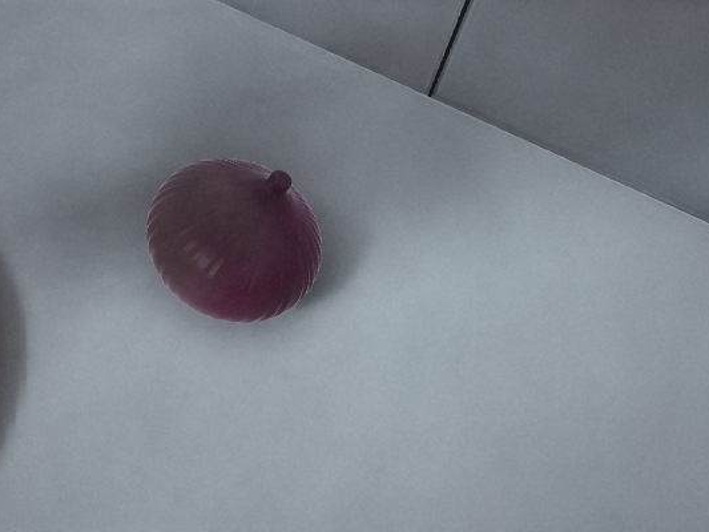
the onion at (232,213) z-depth - 20.3 cm
farther from camera (point (319,33) vs point (32,233)) - point (319,33)
distant one of point (659,230), point (526,327) - point (659,230)
point (696,338) depth value - 29.0 cm
point (507,168) distance to camera - 31.8 cm
